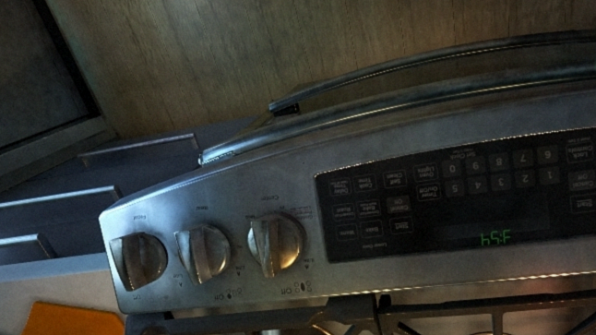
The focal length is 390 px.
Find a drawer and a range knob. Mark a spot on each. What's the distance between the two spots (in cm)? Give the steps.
Drawer: pixel (152, 143), depth ~ 95.8 cm
Range knob: pixel (133, 269), depth ~ 36.7 cm
Offset across the image ~ 35.6 cm
Depth offset = 95.8 - 36.7 = 59.1 cm
Straight-line distance = sqrt(offset across the image**2 + depth offset**2) = sqrt(35.6**2 + 59.1**2) = 69.0 cm
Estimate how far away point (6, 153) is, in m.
1.005
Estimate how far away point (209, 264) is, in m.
0.367
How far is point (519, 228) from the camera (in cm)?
33.2
